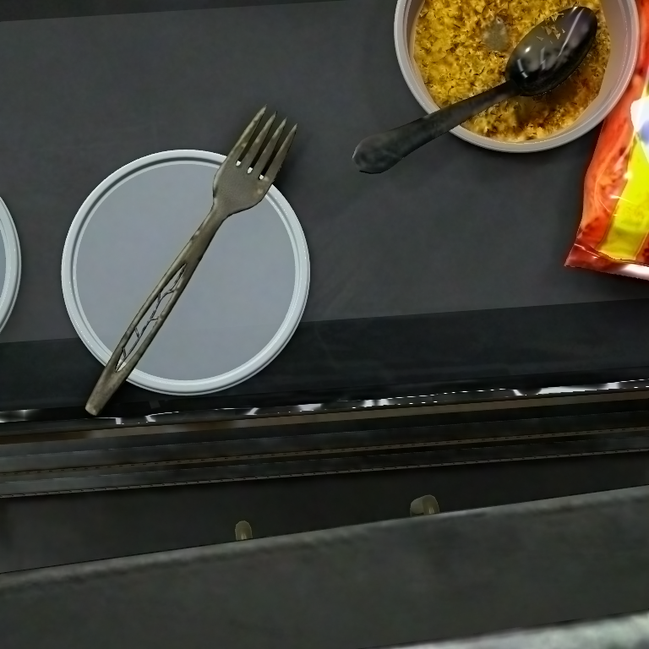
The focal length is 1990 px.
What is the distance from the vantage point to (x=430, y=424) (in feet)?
4.263

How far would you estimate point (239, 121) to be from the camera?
3.206 feet

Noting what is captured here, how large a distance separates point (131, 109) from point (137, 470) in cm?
68.2

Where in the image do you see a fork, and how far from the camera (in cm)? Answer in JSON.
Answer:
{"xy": [239, 193], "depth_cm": 96.2}

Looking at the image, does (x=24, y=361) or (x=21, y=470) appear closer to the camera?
(x=24, y=361)

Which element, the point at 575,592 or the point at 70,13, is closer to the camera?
the point at 575,592

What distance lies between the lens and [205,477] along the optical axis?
1.601 meters

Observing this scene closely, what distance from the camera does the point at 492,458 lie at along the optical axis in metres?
1.612

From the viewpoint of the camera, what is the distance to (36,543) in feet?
5.777

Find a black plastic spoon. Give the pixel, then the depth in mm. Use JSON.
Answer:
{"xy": [528, 75], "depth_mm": 971}

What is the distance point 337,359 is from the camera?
965mm

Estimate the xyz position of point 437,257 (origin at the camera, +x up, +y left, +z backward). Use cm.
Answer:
(3.3, -5.5, -97.3)

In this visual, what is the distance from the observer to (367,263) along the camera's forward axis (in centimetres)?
97.1

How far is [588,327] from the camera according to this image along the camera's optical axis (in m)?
0.972

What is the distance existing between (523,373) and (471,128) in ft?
0.399

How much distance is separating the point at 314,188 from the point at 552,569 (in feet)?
0.714

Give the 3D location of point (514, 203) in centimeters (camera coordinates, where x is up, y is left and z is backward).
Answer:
(6.0, -9.3, -97.8)

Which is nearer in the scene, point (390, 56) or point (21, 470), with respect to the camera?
point (390, 56)

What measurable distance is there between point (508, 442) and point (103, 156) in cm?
73.0
